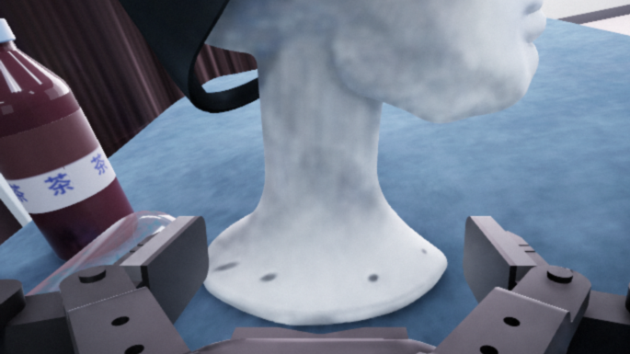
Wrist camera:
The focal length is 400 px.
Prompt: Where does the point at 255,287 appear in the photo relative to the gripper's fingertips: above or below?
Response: below

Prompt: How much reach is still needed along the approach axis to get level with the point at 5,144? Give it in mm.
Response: about 111 millimeters

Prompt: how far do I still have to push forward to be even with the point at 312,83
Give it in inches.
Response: about 1.9 inches

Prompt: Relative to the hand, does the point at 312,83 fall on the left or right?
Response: left

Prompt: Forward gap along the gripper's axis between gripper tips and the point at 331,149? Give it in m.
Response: about 0.057 meters

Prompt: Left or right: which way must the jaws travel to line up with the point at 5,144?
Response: left

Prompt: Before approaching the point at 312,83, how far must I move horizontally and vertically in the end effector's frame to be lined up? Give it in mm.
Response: 12 millimeters to the left; 51 millimeters up

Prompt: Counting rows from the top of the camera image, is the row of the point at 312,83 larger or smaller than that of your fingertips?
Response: smaller

